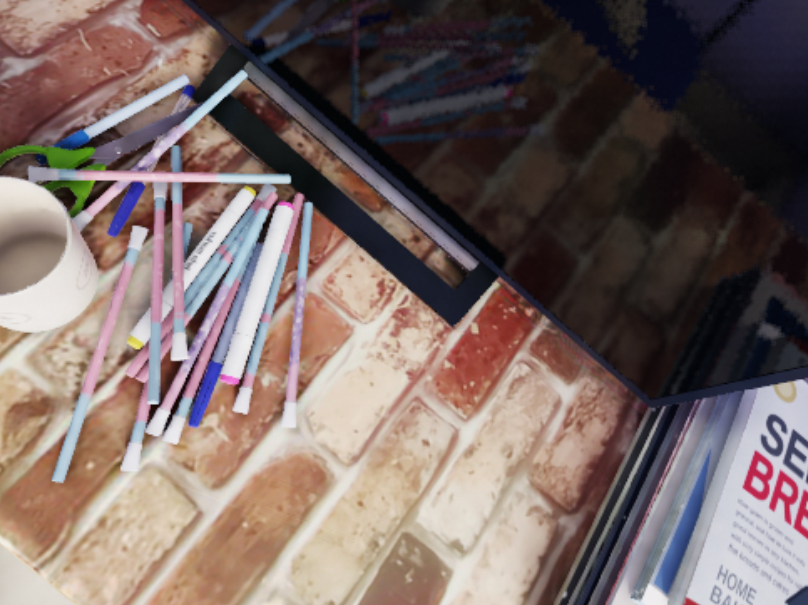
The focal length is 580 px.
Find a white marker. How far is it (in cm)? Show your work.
Position in the image: (233, 366)
Endpoints: (227, 384), (288, 202)
Size in the image = sqrt((288 - 227)**2 + (384 - 202)**2) = 192 px
True size ~ 15.0 cm
Depth = focal length * true size / size in the image = 580 * 15.0 / 192 = 45.3 cm
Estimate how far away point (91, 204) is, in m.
0.442
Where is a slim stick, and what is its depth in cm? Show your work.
Position in the image: (288, 416)
Endpoints: (288, 427), (306, 202)
Size in the image = sqrt((306 - 288)**2 + (427 - 202)**2) = 226 px
True size ~ 18.3 cm
Depth = focal length * true size / size in the image = 580 * 18.3 / 226 = 47.0 cm
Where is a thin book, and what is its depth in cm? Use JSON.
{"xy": [576, 595], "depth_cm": 44.5}
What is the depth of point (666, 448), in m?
0.485
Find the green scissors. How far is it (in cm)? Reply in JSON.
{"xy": [161, 126], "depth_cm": 46.5}
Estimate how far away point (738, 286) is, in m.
0.341
